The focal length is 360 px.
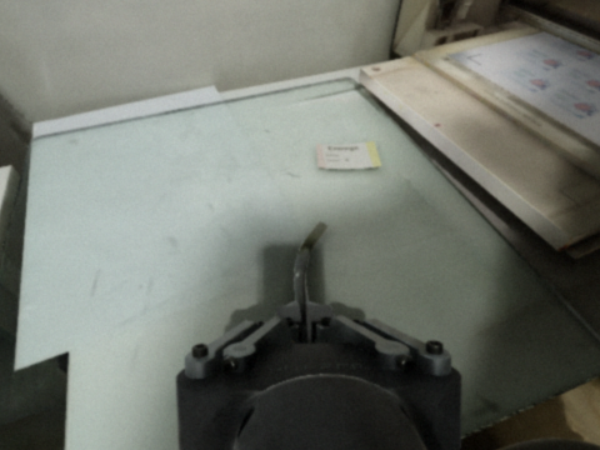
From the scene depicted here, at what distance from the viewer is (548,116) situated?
13.11 inches

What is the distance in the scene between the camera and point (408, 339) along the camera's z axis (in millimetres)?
130

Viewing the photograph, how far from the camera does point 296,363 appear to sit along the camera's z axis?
0.410 feet

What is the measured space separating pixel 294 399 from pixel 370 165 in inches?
10.97

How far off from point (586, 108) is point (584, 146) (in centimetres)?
6.2

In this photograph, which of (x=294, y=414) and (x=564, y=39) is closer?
(x=294, y=414)

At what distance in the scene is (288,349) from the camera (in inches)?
5.37

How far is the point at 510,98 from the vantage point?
35.4 cm

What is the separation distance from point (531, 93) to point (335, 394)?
0.384 meters

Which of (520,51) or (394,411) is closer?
(394,411)

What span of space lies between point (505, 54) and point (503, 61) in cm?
2.1

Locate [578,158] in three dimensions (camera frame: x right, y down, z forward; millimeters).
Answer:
(218, -52, 296)

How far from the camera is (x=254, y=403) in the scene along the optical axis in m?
0.093

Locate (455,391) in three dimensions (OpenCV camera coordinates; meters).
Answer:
(0.047, 0.051, 0.113)

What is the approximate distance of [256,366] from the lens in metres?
0.122

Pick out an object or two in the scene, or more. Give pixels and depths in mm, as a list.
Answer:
- delivery slip [339,159]: 343 mm

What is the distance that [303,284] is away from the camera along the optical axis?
23.2cm

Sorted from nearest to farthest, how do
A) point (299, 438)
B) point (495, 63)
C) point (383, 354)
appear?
point (299, 438) < point (383, 354) < point (495, 63)
